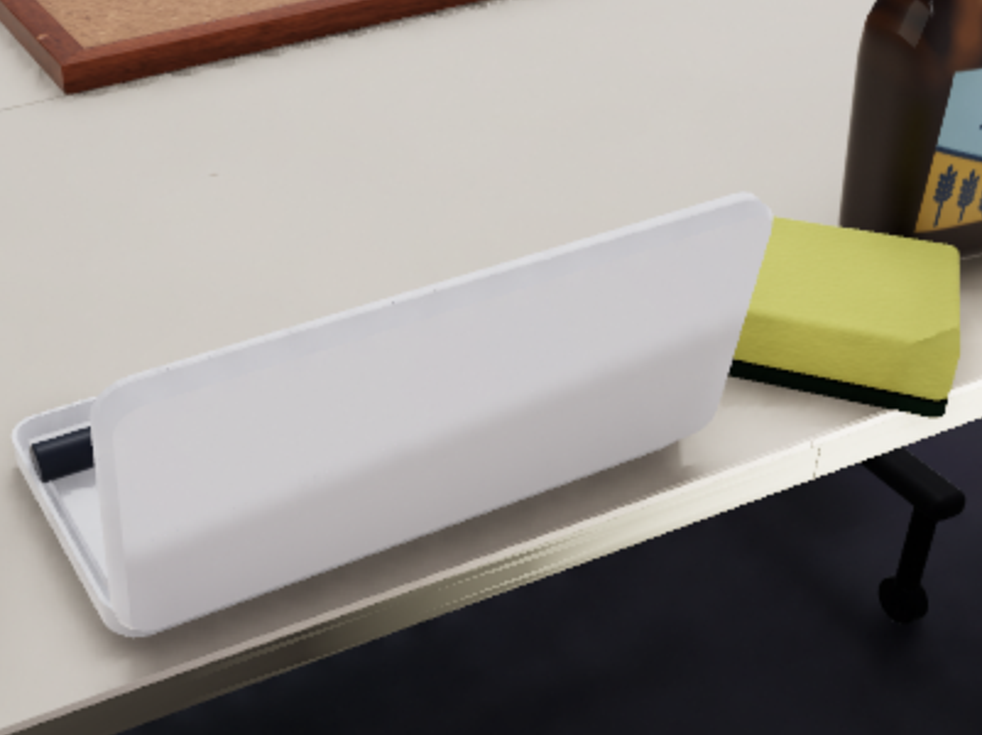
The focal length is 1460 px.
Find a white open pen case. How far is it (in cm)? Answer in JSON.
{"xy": [170, 491], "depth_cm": 36.4}
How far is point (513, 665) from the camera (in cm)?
145.6
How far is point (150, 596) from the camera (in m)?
0.388
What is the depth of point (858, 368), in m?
0.483
